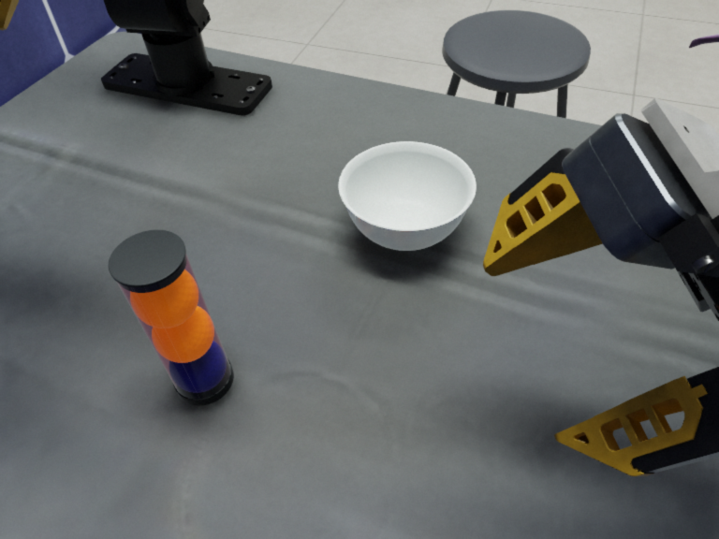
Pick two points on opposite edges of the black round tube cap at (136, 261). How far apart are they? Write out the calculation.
Physical size ≈ 4.2 cm
Opposite edges: (109, 271), (185, 246)
Size in pixels = √((185 − 109)² + (271 − 246)²) = 80 px
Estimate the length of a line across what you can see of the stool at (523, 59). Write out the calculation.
Physical size ≈ 30.9 cm
Opposite edges: (442, 43), (584, 71)
Size in pixels = √((584 − 442)² + (71 − 43)²) = 145 px
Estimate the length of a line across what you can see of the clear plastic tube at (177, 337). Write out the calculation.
Physical size ≈ 3.9 cm
Opposite edges: (153, 347), (213, 323)
Size in pixels = √((213 − 153)² + (347 − 323)²) = 65 px
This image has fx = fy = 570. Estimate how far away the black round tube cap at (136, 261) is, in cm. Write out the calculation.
Depth = focal length × physical size ÷ size in pixels = 570 × 4.2 ÷ 80 = 29.9 cm
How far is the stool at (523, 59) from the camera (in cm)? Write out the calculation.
Depth = focal length × physical size ÷ size in pixels = 570 × 30.9 ÷ 145 = 121.5 cm
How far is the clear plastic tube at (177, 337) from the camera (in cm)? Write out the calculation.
Depth = focal length × physical size ÷ size in pixels = 570 × 3.9 ÷ 65 = 34.2 cm
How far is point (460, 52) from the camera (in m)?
1.242
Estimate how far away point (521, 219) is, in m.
0.278
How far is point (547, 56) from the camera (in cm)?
121.6
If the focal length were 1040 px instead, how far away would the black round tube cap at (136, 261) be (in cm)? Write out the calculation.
Depth = focal length × physical size ÷ size in pixels = 1040 × 4.2 ÷ 80 = 54.6 cm
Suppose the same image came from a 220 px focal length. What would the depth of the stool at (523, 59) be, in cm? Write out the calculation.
Depth = focal length × physical size ÷ size in pixels = 220 × 30.9 ÷ 145 = 46.9 cm
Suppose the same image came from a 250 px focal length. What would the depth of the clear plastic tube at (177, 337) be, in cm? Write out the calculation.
Depth = focal length × physical size ÷ size in pixels = 250 × 3.9 ÷ 65 = 15.0 cm
